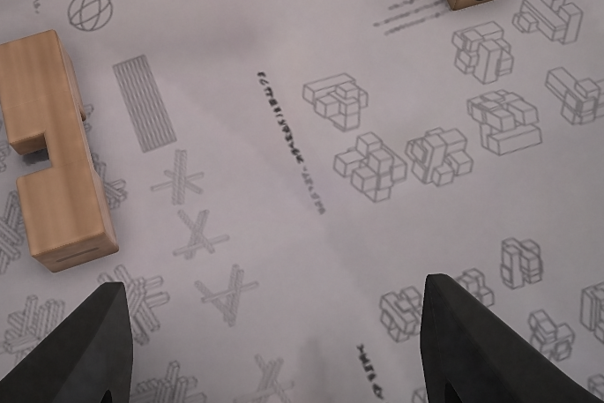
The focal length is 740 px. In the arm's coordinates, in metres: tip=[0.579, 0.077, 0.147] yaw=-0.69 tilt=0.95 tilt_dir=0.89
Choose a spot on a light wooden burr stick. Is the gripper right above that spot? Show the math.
Light wooden burr stick: pixel (33, 65)
Spot straight below the gripper: (281, 371)
Gap right in the image ≈ -0.064 m
Gap up in the image ≈ 0.078 m
Image right, in the arm's axes = (cos(yaw), sin(yaw)) = (cos(-0.69), sin(-0.69)) = (0.771, -0.637)
Image up, in the arm's axes = (-sin(yaw), cos(yaw)) = (0.637, 0.771)
Move = gap right × image right + gap up × image up = -0.064 × (0.771, -0.637) + 0.078 × (0.637, 0.771) = (0.000, 0.101) m
New position = tip + move = (0.579, 0.077) + (0.000, 0.101) = (0.579, 0.178) m
Distance to move = √(0.000² + 0.101²) = 0.101 m
Lined up (within 0.02 m)? 0.101 ≥ 0.02, so no
